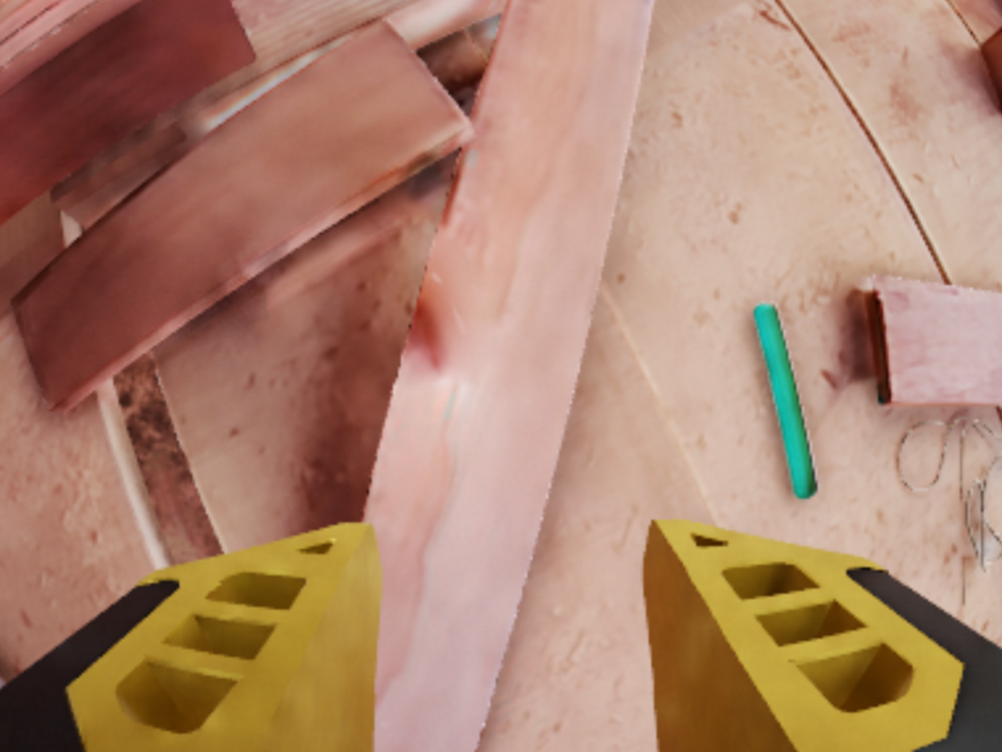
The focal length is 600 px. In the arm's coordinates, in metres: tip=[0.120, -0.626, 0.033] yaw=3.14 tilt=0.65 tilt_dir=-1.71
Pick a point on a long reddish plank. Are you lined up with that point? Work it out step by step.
Long reddish plank: at (446, 510)
Spot straight below the gripper: (473, 493)
Gap right in the picture: about -0.009 m
Gap up in the picture: about -0.006 m
Picture right, in the arm's axes = (cos(yaw), sin(yaw)) = (cos(3.14), sin(3.14)) = (-1.000, 0.002)
Picture up, in the arm's axes = (-sin(yaw), cos(yaw)) = (-0.002, -1.000)
Move = gap right * picture right + gap up * picture up = -0.009 * (-1.000, 0.002) + (-0.006) * (-0.002, -1.000) = (0.009, 0.006) m
Target = tip + move = (0.120, -0.626) + (0.009, 0.006) = (0.129, -0.620) m
Distance to move = sqrt(0.009^2 + 0.006^2) = 0.011 m
Lined up (within 0.02 m)? 0.011 < 0.02, so yes
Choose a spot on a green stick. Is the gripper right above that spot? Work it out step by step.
Green stick: at (795, 457)
Spot straight below the gripper: (473, 493)
Gap right in the picture: about 0.141 m
Gap up in the picture: about 0.005 m
Picture right, in the arm's axes = (cos(yaw), sin(yaw)) = (cos(3.14), sin(3.14)) = (-1.000, 0.002)
Picture up, in the arm's axes = (-sin(yaw), cos(yaw)) = (-0.002, -1.000)
Move = gap right * picture right + gap up * picture up = 0.141 * (-1.000, 0.002) + 0.005 * (-0.002, -1.000) = (-0.141, -0.005) m
Target = tip + move = (0.120, -0.626) + (-0.141, -0.005) = (-0.021, -0.631) m
Distance to move = sqrt((-0.141)^2 + (-0.005)^2) = 0.141 m
Lined up (within 0.02 m)? 0.141 >= 0.02, so no
